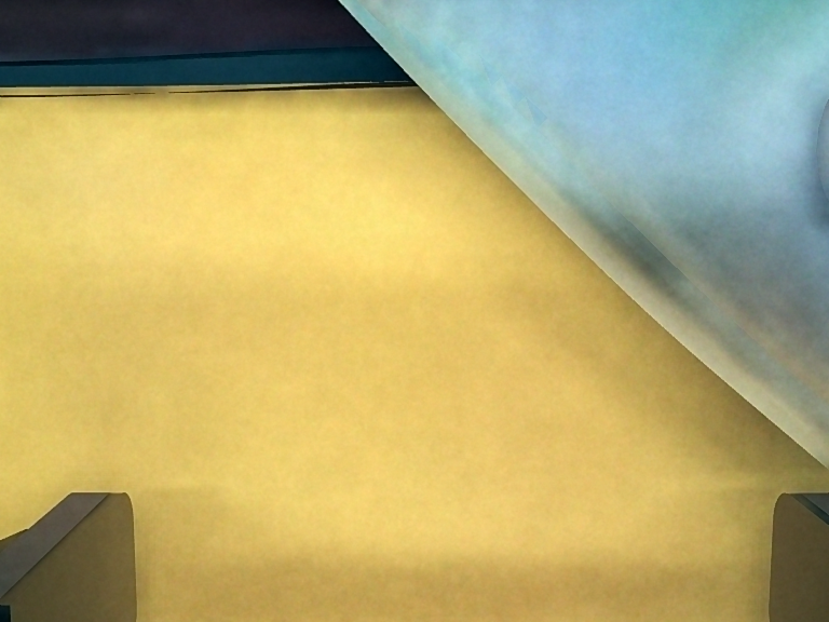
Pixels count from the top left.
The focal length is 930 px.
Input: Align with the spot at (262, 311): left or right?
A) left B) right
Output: A) left
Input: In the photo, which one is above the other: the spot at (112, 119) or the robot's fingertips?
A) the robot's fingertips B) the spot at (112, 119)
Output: B) the spot at (112, 119)
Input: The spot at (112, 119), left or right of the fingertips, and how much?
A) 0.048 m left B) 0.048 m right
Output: A) 0.048 m left
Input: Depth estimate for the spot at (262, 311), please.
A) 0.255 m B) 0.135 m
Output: B) 0.135 m
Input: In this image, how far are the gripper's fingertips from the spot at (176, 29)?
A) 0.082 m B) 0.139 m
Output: A) 0.082 m
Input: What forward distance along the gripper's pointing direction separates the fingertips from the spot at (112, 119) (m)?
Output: 0.009 m.
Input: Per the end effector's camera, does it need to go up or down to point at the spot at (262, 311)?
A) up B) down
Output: A) up
